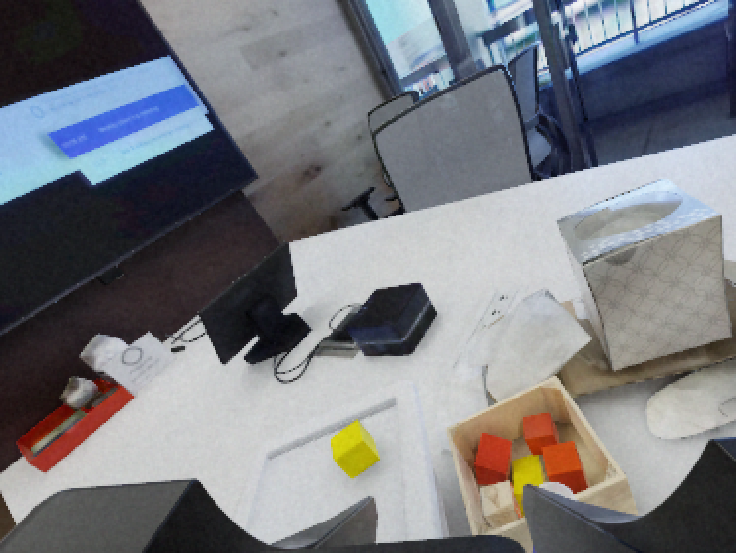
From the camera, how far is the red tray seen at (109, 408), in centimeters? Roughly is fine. approximately 117 centimeters
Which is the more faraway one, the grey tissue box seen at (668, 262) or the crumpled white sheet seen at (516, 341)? the crumpled white sheet
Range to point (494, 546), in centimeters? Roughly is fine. approximately 3 centimeters
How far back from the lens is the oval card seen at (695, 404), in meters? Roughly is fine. approximately 0.32 meters
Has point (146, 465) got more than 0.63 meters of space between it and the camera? yep
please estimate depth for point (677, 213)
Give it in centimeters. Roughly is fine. approximately 30 centimeters
